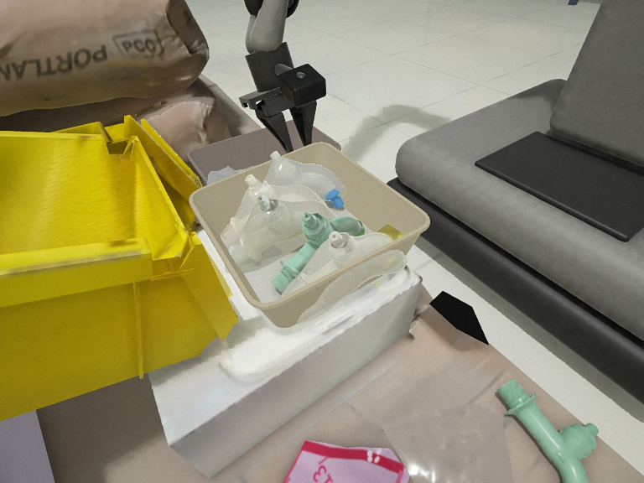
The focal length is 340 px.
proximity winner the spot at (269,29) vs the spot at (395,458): The spot at (395,458).
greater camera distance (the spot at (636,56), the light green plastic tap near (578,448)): The spot at (636,56).
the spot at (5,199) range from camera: 26.0 cm.
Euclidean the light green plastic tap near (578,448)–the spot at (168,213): 42.4 cm.
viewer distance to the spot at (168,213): 33.9 cm.
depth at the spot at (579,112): 45.9 cm.
